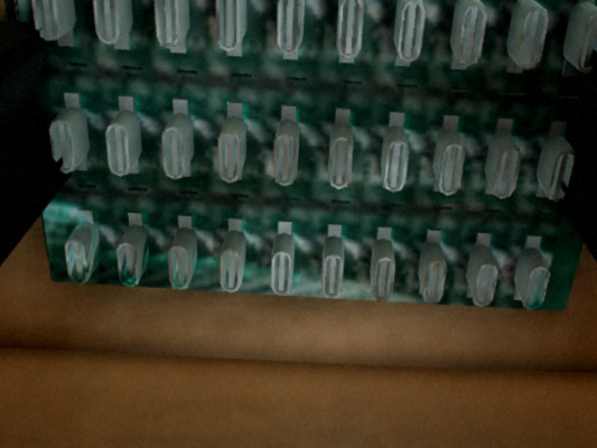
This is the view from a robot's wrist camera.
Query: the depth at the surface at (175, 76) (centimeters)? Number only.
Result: 9.8
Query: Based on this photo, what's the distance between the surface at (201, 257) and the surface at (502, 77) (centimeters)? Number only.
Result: 5.2
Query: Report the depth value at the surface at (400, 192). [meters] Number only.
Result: 0.104
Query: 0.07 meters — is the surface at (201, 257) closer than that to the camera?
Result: No.
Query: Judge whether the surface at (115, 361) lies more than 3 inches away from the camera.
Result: Yes.
